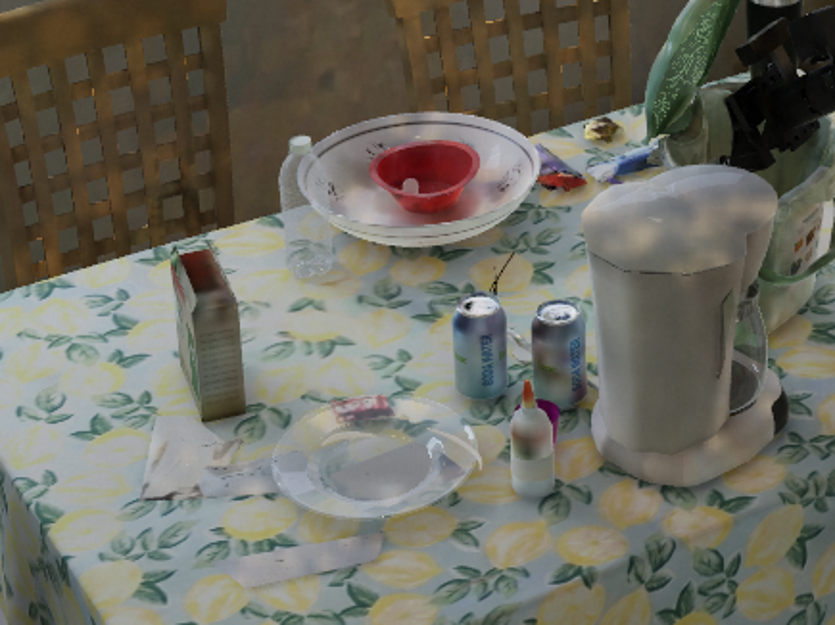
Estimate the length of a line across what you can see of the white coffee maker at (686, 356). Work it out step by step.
Actual size ≈ 36.4 cm
Opposite edges: (678, 167), (693, 484)
Size in the image = √((693 − 678)² + (484 − 167)²) = 317 px
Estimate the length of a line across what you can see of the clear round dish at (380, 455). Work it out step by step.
Actual size ≈ 23.5 cm
Opposite edges: (274, 477), (475, 437)
Size in the image = √((475 − 274)² + (477 − 437)²) = 205 px
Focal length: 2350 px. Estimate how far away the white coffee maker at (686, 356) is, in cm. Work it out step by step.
Distance = focal length × actual size ÷ size in the image = 2350 × 36.4 ÷ 317 = 269.8 cm
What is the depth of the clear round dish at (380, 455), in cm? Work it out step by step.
Distance = focal length × actual size ÷ size in the image = 2350 × 23.5 ÷ 205 = 269.4 cm
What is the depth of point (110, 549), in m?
2.601
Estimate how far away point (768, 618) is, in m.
2.745
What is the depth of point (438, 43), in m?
3.575
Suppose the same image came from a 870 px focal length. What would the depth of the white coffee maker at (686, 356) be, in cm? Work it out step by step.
Distance = focal length × actual size ÷ size in the image = 870 × 36.4 ÷ 317 = 99.9 cm
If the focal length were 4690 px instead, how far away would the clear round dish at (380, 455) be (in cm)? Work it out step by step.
Distance = focal length × actual size ÷ size in the image = 4690 × 23.5 ÷ 205 = 537.6 cm
